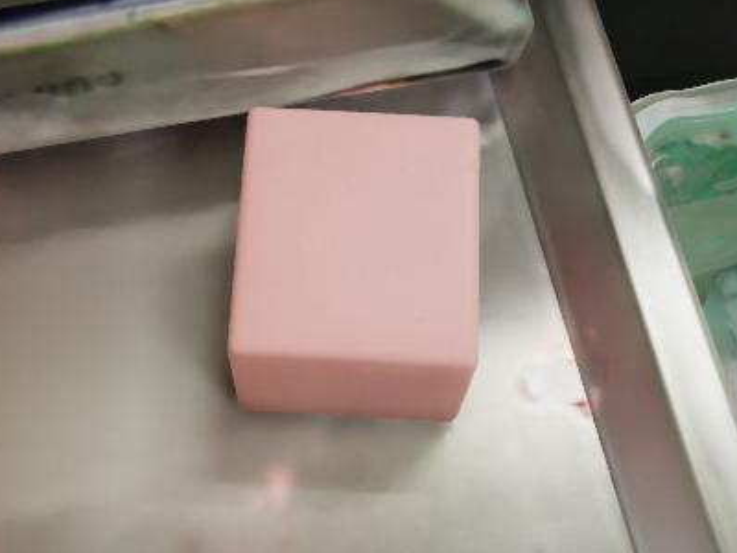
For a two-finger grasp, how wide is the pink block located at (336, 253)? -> 88 millimetres
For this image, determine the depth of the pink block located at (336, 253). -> 397 millimetres
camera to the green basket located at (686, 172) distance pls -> 588 millimetres
